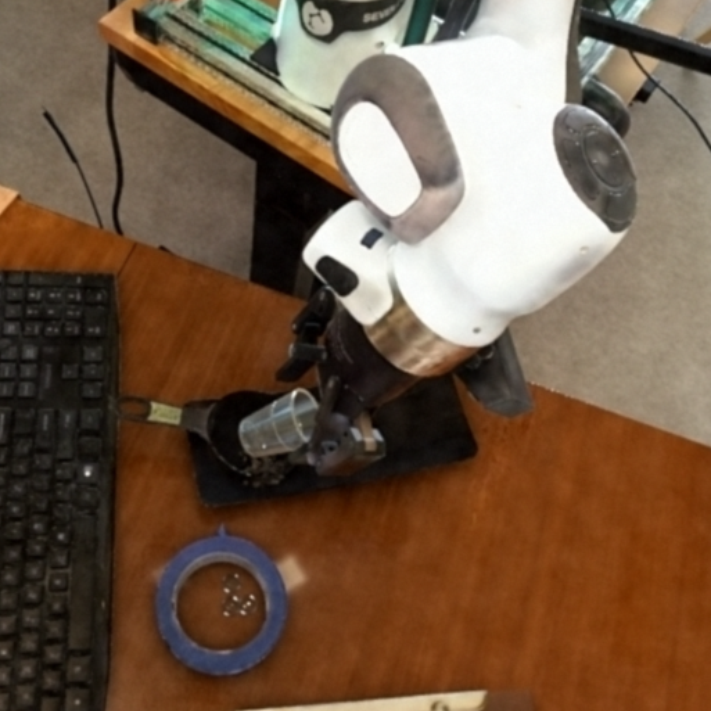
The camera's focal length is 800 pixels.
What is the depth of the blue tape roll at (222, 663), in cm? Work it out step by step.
Actual span ≈ 10.8 cm
Edges: (173, 653), (269, 557)
Apparent span = √((269 - 173)² + (653 - 557)²) = 136 px
Depth = focal length · actual span / apparent span = 800 · 10.8 / 136 = 63.5 cm
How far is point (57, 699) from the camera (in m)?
0.622
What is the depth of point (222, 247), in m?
1.767
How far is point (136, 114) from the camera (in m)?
1.925
